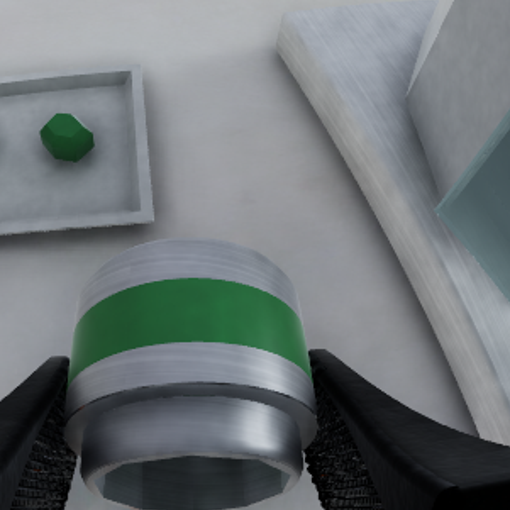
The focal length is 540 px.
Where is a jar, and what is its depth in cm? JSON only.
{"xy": [166, 344], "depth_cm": 9.2}
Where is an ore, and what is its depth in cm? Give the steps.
Position in the image: (72, 131)
Endpoints: (51, 154), (83, 122)
Size in pixels = sqrt((83 - 51)**2 + (154 - 122)**2) = 45 px
True size ~ 1.6 cm
Depth = focal length * true size / size in pixels = 540 * 1.6 / 45 = 19.2 cm
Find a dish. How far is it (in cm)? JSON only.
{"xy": [21, 187], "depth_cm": 18.6}
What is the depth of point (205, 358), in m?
0.090
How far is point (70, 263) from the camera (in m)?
0.178
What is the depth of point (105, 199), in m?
0.184
